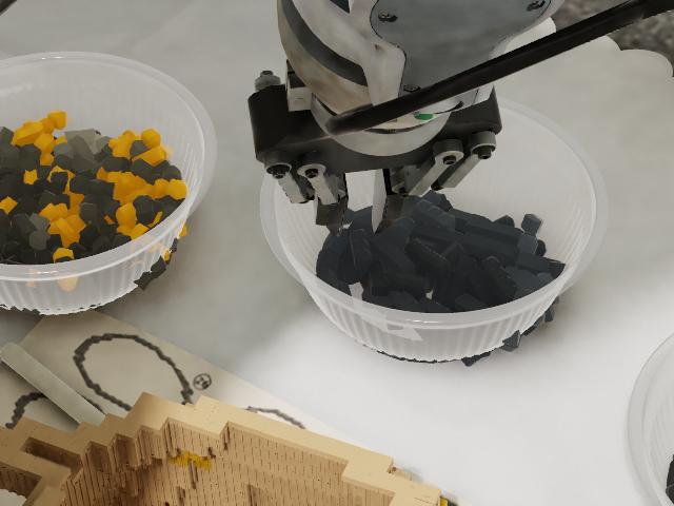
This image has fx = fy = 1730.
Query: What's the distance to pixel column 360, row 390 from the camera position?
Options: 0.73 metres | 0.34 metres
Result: 0.73 metres
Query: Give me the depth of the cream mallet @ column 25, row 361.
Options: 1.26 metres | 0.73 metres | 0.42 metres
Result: 0.73 metres
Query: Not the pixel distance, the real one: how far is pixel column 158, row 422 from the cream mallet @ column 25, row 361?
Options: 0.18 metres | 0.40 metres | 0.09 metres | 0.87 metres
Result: 0.18 metres
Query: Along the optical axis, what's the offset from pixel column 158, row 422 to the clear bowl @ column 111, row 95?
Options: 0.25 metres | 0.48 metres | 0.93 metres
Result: 0.25 metres
